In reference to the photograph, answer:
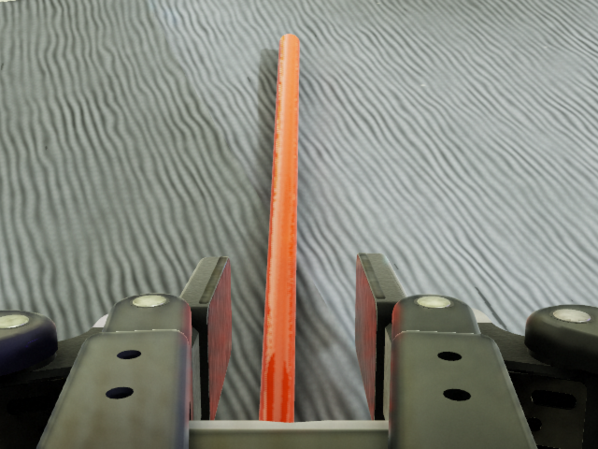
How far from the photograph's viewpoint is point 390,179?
0.202 meters

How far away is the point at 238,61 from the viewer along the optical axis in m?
0.247

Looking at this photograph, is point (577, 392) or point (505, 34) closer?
point (577, 392)

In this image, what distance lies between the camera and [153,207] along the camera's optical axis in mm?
191

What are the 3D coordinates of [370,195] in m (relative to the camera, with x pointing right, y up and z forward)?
(0.021, 0.008, 0.195)

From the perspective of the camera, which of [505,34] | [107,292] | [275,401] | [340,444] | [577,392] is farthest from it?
[505,34]

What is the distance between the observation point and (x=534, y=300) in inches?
6.66

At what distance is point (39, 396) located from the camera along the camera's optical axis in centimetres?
9.0

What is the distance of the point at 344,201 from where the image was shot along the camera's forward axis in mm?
192

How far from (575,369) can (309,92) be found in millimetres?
162

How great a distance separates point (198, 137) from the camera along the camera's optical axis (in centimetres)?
21.2

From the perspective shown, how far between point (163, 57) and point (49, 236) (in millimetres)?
91

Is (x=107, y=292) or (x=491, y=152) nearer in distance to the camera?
(x=107, y=292)

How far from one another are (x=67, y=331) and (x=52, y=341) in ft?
0.237

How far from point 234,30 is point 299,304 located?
13.7 cm

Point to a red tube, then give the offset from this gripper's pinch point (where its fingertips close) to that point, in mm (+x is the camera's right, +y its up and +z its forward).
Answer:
(285,154), offset (-3, 36, 48)

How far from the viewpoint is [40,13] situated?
26.8cm

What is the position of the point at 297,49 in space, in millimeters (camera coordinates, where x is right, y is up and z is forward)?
(-1, 62, 235)
